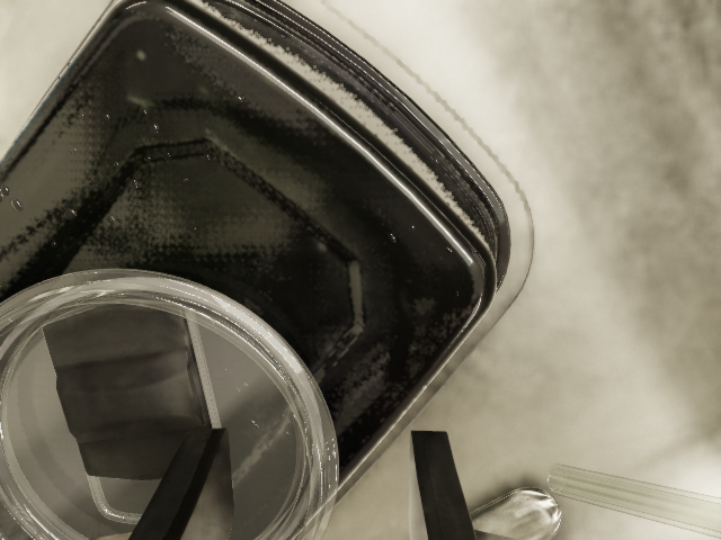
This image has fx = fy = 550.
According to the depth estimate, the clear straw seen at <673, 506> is 0.154 m from the camera.
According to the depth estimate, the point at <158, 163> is 0.123 m from the camera.
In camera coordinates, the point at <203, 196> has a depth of 0.124 m.
